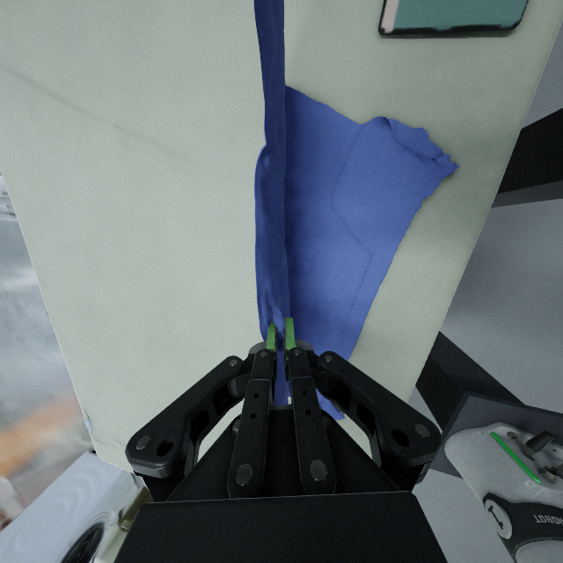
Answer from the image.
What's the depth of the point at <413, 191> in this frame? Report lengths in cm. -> Estimated at 29.8 centimeters.
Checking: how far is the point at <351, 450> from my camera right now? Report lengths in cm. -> It's about 6.8 centimeters away.
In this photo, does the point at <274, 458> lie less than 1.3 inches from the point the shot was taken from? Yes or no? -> no
